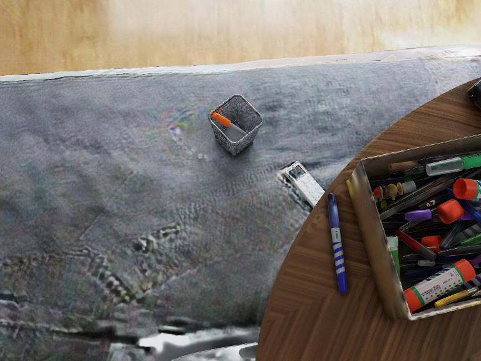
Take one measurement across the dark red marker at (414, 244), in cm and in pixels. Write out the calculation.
Actual size ≈ 6.0 cm
Edge pixels: (396, 231), (435, 259)
Apparent size = sqrt((435 - 396)^2 + (259 - 231)^2) = 48 px
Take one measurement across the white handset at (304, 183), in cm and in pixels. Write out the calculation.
Actual size ≈ 4.6 cm
Edge pixels: (298, 189), (312, 177)
Apparent size = sqrt((312 - 298)^2 + (189 - 177)^2) = 18 px
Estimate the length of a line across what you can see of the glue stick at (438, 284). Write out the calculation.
Actual size ≈ 2.6 cm
Edge pixels: (433, 275), (444, 294)
Apparent size = sqrt((444 - 433)^2 + (294 - 275)^2) = 22 px
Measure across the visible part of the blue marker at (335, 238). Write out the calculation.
Actual size ≈ 13.6 cm
Edge pixels: (330, 193), (343, 292)
Apparent size = sqrt((343 - 330)^2 + (292 - 193)^2) = 100 px
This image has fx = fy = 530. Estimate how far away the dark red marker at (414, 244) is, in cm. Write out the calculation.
Depth = focal length * actual size / apparent size = 530 * 6.0 / 48 = 66.2 cm
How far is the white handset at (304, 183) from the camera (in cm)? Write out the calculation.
Depth = focal length * actual size / apparent size = 530 * 4.6 / 18 = 135.4 cm
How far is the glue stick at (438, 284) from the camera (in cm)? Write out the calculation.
Depth = focal length * actual size / apparent size = 530 * 2.6 / 22 = 62.6 cm
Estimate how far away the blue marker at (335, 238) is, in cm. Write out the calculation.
Depth = focal length * actual size / apparent size = 530 * 13.6 / 100 = 72.1 cm
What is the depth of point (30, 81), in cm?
138.8
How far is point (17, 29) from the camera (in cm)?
187.6
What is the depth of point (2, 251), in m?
1.226
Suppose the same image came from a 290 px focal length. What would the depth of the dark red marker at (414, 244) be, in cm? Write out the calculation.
Depth = focal length * actual size / apparent size = 290 * 6.0 / 48 = 36.2 cm
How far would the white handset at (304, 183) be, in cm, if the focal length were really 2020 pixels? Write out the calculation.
Depth = focal length * actual size / apparent size = 2020 * 4.6 / 18 = 516.2 cm
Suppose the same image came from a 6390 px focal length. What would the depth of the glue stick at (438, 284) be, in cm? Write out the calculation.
Depth = focal length * actual size / apparent size = 6390 * 2.6 / 22 = 755.2 cm
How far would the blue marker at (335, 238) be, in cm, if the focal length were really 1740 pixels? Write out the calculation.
Depth = focal length * actual size / apparent size = 1740 * 13.6 / 100 = 236.6 cm
